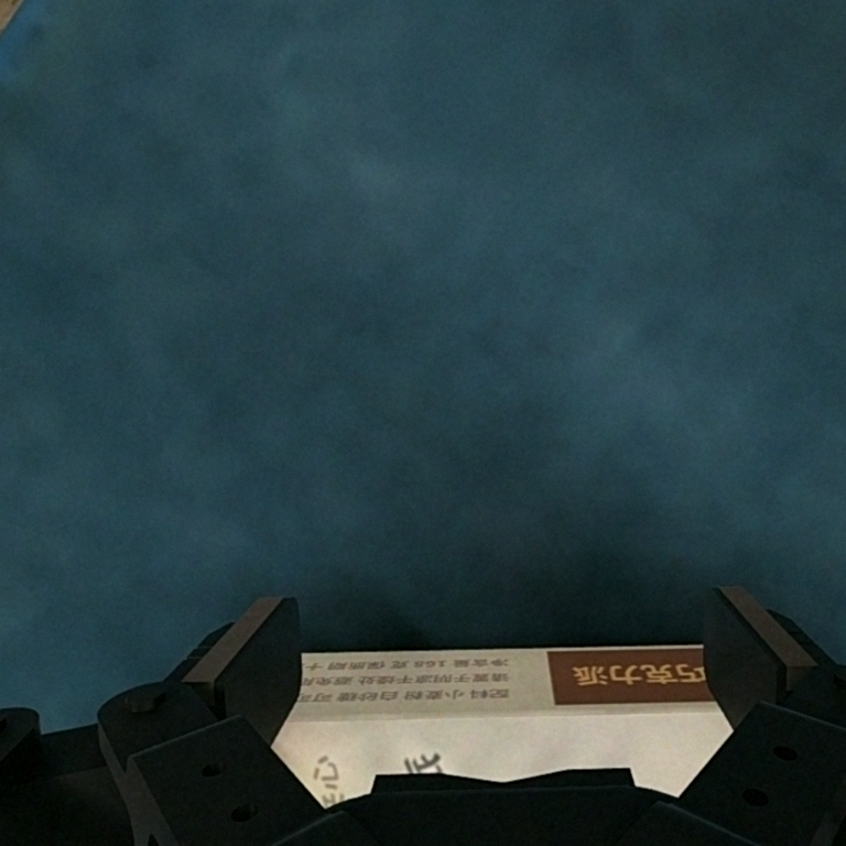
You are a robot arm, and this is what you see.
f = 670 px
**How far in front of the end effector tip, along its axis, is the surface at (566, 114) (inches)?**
1.6

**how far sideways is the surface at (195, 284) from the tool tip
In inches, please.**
left by 3.2

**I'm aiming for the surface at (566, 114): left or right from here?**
right

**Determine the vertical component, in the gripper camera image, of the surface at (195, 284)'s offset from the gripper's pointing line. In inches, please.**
up by 3.0

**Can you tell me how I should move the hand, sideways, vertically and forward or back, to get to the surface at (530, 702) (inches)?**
right by 0.3 / down by 1.0 / forward by 0.5

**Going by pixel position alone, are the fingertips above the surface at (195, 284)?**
no

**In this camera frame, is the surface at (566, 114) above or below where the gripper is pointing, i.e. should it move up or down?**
up

